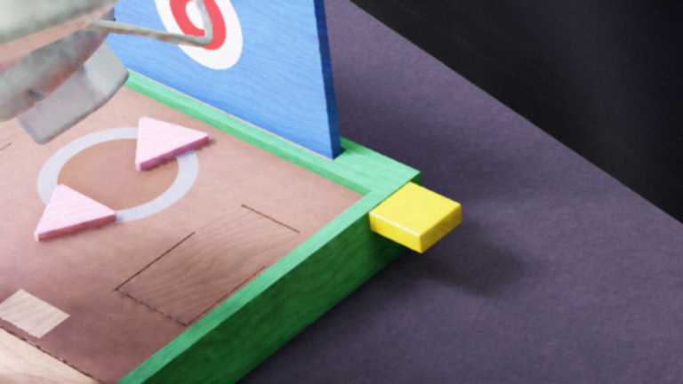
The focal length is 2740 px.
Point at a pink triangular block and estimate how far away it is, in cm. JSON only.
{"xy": [159, 133], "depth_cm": 139.8}
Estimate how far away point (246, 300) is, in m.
1.282
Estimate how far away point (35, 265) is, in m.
1.328
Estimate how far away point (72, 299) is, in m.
1.304
